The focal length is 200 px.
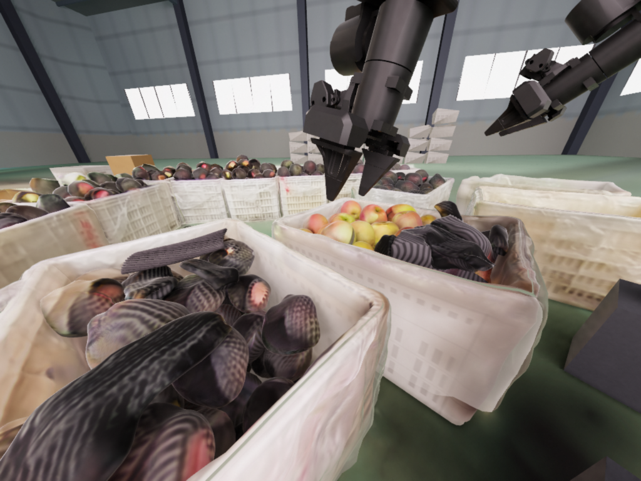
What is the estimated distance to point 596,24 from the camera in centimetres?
31.8

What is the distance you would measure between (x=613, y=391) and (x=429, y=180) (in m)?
0.96

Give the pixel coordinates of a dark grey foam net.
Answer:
(213, 245)

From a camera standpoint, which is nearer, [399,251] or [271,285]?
[399,251]

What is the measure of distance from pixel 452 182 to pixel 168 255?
3.937 feet

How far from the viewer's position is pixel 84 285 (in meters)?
0.29

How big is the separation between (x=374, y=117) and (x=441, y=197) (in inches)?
34.60

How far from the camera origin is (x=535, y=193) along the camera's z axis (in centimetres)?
78.2

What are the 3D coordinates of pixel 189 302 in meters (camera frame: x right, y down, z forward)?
(-0.205, 0.097, 0.307)

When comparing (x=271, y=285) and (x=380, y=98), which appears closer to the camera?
(x=380, y=98)

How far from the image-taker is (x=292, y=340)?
26.4 cm

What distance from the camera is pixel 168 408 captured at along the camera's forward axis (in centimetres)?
18.7

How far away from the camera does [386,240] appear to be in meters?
0.40

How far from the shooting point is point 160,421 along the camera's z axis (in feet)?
0.55

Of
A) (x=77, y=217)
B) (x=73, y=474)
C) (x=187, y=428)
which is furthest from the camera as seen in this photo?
(x=77, y=217)

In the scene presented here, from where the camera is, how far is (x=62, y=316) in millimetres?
271

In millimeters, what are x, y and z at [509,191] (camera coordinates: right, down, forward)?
(796, -205, 823)

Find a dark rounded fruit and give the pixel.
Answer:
(288, 333)

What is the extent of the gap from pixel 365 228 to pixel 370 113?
25.0 centimetres
